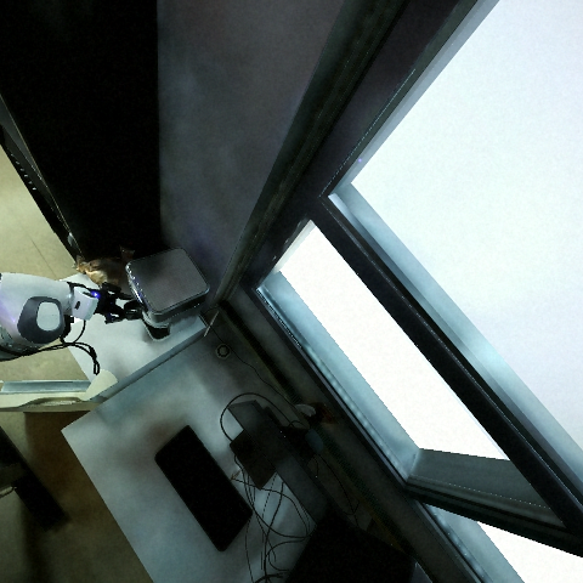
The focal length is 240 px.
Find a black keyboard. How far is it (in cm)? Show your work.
Pixel: (228, 516)
Edges: (169, 440), (237, 534)
Apparent size = sqrt((237 - 169)^2 + (534 - 440)^2) = 116 px
Real size: about 45.6 cm
Depth = focal length * real size / apparent size = 240 * 45.6 / 116 = 94.3 cm
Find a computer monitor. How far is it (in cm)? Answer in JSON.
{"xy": [272, 437], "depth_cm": 74.2}
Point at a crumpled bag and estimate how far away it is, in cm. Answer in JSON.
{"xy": [100, 271], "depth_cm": 96.9}
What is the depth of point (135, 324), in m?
0.994
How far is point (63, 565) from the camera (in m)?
1.166
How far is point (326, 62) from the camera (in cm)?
36.0
